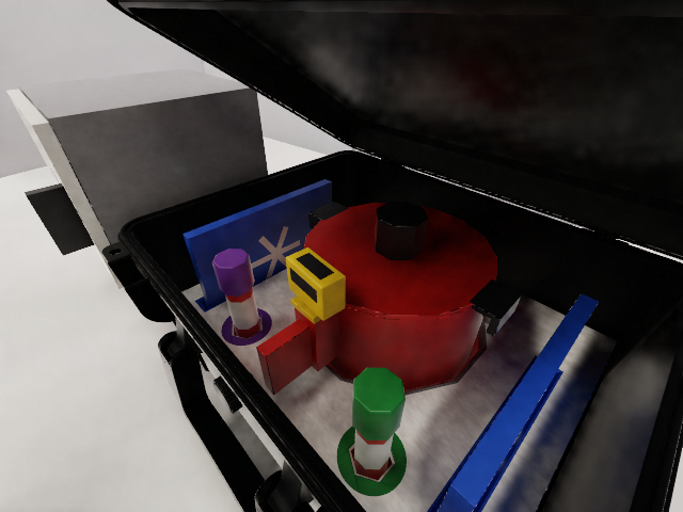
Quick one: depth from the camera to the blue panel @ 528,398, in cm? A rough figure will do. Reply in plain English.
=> 12 cm.
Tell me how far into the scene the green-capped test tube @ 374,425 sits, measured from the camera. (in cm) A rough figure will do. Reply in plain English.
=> Roughly 12 cm from the viewpoint.
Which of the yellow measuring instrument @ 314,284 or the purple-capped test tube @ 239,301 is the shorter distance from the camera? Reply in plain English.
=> Pretty sure it's the yellow measuring instrument.
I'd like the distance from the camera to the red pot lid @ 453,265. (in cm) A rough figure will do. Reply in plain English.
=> I'd say 19 cm.
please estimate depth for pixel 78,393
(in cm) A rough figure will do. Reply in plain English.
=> It's about 23 cm away.
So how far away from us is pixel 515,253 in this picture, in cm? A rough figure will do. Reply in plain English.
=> It's 24 cm away.
